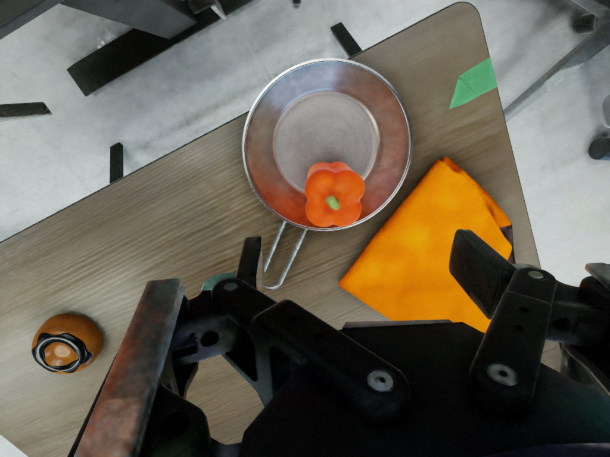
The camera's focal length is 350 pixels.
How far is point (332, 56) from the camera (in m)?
0.901
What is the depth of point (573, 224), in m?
1.120
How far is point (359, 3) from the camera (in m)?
0.856
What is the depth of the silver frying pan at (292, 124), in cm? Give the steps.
Physical span ≈ 13.5 cm
Opposite edges: (249, 181), (412, 155)
Span in the image = √((412 - 249)² + (181 - 155)²) = 165 px
Distance = focal length · physical span / span in the image = 350 · 13.5 / 165 = 28.6 cm
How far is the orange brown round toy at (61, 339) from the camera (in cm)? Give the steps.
Physical span ≈ 5.9 cm
Opposite edges: (42, 324), (91, 364)
Span in the image = √((91 - 42)² + (364 - 324)²) = 63 px
Distance = focal length · physical span / span in the image = 350 · 5.9 / 63 = 32.8 cm
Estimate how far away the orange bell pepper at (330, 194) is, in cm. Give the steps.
Physical span ≈ 4.3 cm
Opposite edges: (305, 194), (363, 194)
Span in the image = 363 - 305 = 58 px
Distance = focal length · physical span / span in the image = 350 · 4.3 / 58 = 25.9 cm
